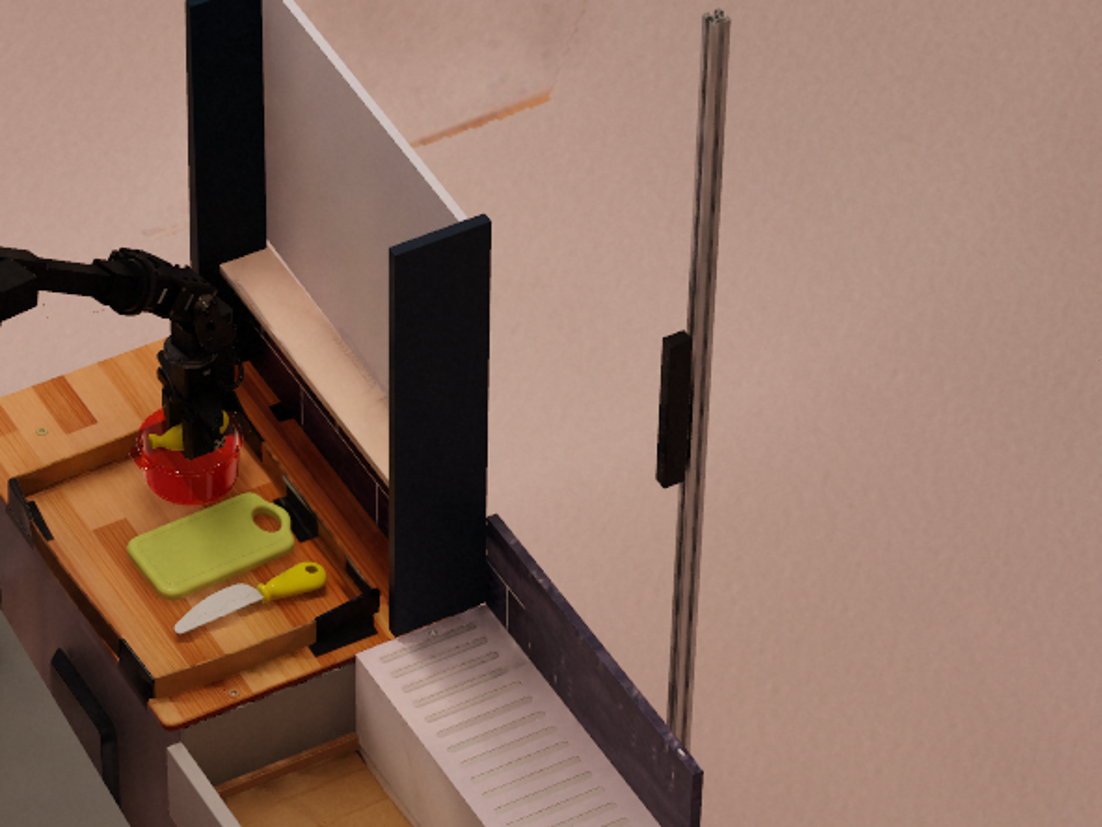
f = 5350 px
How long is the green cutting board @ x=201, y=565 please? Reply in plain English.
I'd guess 14 cm.
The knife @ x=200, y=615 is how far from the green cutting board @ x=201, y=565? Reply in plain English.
Somewhere around 6 cm.
